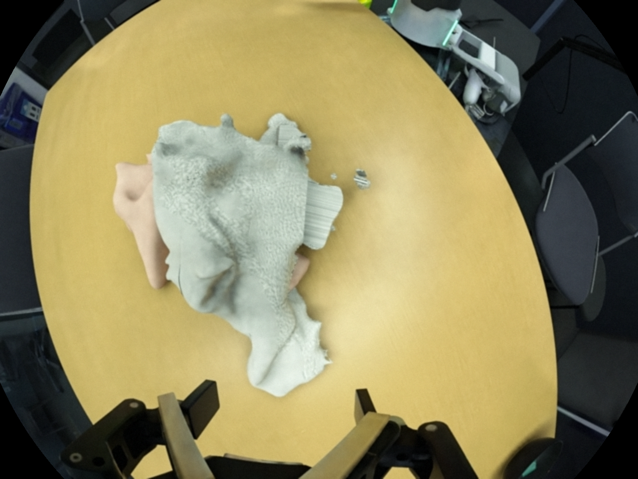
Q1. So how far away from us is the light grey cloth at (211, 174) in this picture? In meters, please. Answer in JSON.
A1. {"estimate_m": 0.158}

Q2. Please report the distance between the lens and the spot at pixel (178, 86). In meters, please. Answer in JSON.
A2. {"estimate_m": 0.302}

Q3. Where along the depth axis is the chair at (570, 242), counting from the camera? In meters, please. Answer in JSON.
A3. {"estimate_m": 0.536}

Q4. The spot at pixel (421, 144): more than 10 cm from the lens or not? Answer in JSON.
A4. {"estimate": true}

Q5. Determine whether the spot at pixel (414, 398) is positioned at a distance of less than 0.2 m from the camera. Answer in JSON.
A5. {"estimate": false}

